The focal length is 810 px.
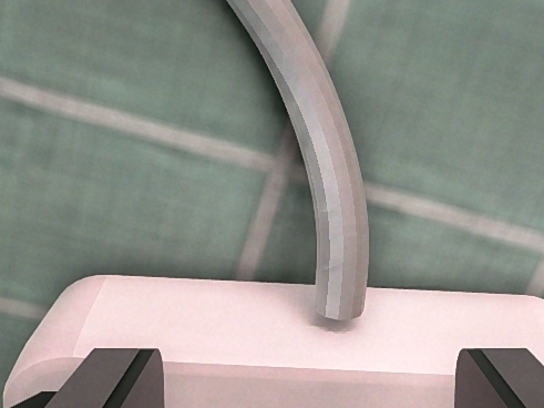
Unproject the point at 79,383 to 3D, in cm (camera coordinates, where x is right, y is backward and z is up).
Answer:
(-1.8, -7.7, -1.7)

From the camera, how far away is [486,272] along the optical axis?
13.5 cm

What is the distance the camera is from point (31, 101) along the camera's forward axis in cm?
12.4

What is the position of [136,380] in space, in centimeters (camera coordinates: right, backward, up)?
(-1.3, -7.7, -1.7)

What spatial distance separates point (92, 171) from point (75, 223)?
0.033ft

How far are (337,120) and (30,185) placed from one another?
0.167 feet

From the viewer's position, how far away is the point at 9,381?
0.116m

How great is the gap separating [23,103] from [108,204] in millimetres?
20

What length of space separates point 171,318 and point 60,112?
0.036m

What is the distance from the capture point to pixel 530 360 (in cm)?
8.2

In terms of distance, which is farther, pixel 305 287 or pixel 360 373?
pixel 305 287

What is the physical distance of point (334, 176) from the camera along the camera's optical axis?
114 mm

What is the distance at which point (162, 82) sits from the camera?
0.401 ft

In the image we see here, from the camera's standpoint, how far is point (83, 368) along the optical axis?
0.080 m

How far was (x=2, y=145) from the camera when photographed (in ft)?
0.418

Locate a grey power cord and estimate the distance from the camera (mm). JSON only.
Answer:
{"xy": [275, 7], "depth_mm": 112}
